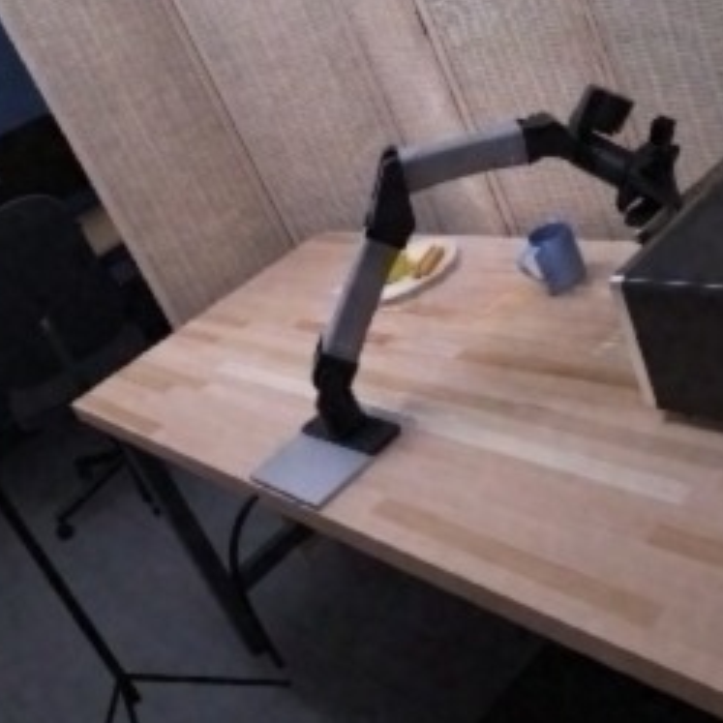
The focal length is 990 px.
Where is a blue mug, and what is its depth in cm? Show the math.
Position in the image: (550, 254)
Endpoints: (537, 229), (562, 290)
Size in the image = √((562 − 537)² + (290 − 229)²) = 66 px
Actual size ≈ 11.9 cm
Distance from the camera = focal length × actual size / size in the image = 990 × 11.9 / 66 = 178.5 cm
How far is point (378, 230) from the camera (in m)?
1.418
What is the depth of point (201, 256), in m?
2.435
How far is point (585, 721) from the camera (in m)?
1.765
